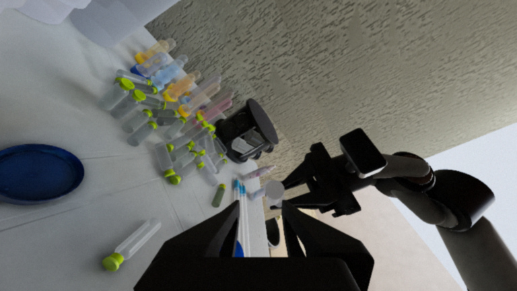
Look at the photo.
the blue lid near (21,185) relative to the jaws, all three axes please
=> left: 224 millimeters / up: 11 millimeters / forward: 16 millimeters
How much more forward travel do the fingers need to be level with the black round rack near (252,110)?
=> ~381 millimeters
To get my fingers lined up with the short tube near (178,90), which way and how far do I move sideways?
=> left: 193 millimeters
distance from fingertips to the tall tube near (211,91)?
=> ~336 millimeters
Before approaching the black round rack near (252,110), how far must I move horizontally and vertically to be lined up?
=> left: 21 millimeters / up: 58 millimeters
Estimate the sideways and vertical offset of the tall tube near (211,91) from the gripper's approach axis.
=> left: 117 millimeters / up: 108 millimeters
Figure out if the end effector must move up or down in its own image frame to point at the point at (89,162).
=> up
